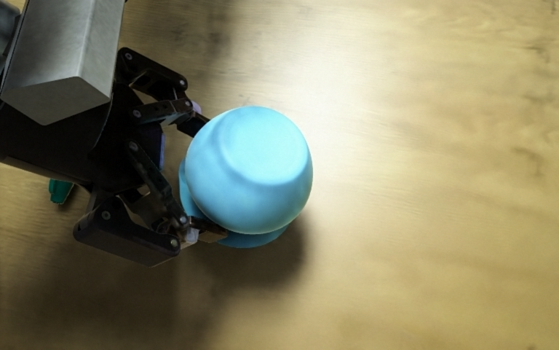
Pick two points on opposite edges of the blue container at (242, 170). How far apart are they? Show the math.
Actual size: about 9.4 cm
Edge pixels: (198, 131), (294, 217)
Size in pixels = sqrt((294 - 198)^2 + (217 - 131)^2) = 129 px
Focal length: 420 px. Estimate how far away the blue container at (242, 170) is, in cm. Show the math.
Distance from the camera = focal length * actual size / size in pixels = 420 * 9.4 / 129 = 30.6 cm
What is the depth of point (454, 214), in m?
0.399
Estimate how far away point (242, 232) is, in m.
0.305
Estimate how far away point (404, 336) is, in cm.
37.0
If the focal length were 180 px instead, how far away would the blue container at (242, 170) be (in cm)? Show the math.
Distance from the camera = focal length * actual size / size in pixels = 180 * 9.4 / 129 = 13.1 cm
